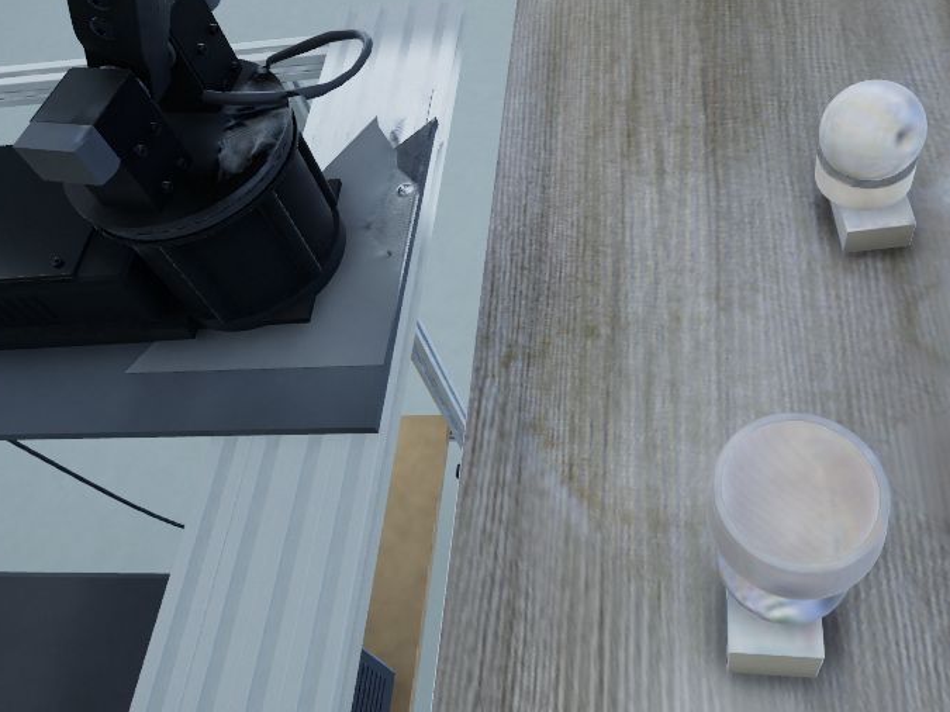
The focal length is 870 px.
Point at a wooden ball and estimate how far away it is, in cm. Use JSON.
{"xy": [862, 117], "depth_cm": 35.2}
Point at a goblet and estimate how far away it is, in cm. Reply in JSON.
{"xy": [800, 496], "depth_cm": 26.3}
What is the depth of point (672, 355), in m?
0.375
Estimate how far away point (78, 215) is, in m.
0.397
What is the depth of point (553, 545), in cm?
33.6
